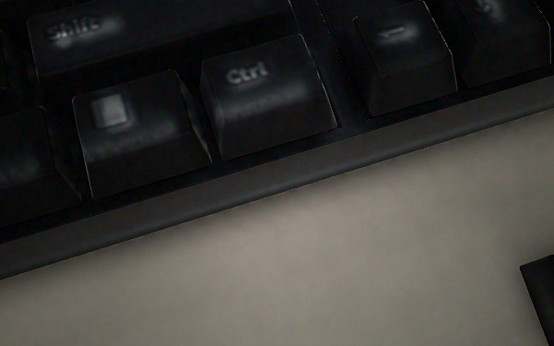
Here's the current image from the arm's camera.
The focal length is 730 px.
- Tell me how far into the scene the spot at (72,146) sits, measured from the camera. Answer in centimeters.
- 14.4 cm
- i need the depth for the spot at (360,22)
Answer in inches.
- 5.4 in
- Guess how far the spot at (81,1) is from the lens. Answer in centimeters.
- 14.4 cm
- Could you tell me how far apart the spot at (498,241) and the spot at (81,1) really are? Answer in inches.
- 3.7 in
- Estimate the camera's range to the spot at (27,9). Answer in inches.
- 5.6 in
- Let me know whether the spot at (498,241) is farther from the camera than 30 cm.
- no
